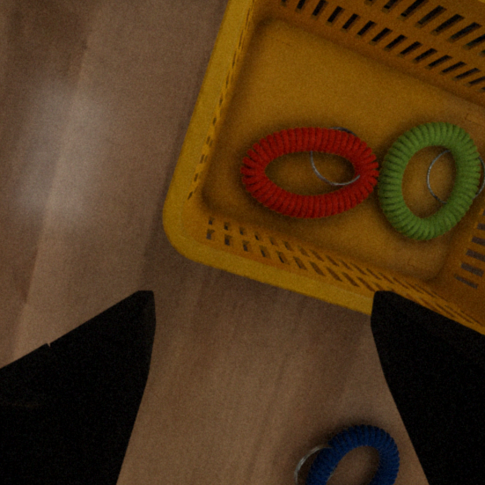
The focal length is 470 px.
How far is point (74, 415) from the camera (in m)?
0.068
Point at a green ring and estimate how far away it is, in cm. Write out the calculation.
Pixel: (459, 209)
Opposite edges: (388, 220), (469, 138)
Size in the image = sqrt((469 - 388)^2 + (220 - 138)^2) = 115 px
True size ≈ 5.0 cm
Depth = focal length * true size / size in the image = 470 * 5.0 / 115 = 20.4 cm
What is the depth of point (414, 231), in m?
0.213
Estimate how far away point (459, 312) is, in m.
0.193
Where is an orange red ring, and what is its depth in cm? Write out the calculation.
Pixel: (321, 137)
Opposite edges: (240, 172), (379, 172)
Size in the image = 379 - 240 = 139 px
True size ≈ 6.1 cm
Depth = focal length * true size / size in the image = 470 * 6.1 / 139 = 20.6 cm
